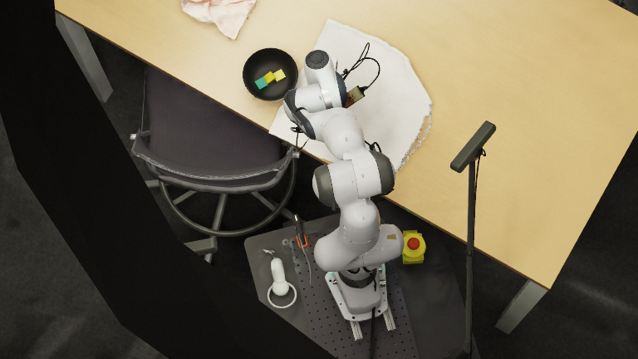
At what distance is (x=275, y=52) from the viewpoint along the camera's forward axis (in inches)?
173.81

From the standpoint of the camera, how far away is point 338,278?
4.25 m

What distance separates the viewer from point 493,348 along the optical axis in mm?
5240

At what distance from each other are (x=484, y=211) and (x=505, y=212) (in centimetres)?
6.3

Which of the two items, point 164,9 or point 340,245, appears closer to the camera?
point 340,245

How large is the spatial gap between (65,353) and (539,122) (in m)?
2.00

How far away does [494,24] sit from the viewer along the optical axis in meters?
4.48

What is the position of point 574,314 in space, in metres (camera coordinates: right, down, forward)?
(0.946, 0.500, 5.269)

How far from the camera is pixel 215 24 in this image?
4473 mm

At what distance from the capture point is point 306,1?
4.50 m

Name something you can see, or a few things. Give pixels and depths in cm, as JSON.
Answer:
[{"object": "controller", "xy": [276, 268], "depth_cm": 436.3}, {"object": "black bowl", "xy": [257, 67], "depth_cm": 444.0}, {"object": "chair", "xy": [212, 146], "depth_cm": 461.8}]

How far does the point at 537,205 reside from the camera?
170.66 inches

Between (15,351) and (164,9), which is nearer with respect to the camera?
(164,9)

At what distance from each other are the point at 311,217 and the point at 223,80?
1061 mm

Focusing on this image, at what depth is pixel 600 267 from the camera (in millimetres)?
5312

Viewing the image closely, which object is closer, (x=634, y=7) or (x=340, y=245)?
(x=340, y=245)

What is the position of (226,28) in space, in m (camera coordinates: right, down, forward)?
(-0.291, -0.474, 4.471)

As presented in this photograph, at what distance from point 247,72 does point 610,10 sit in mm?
1158
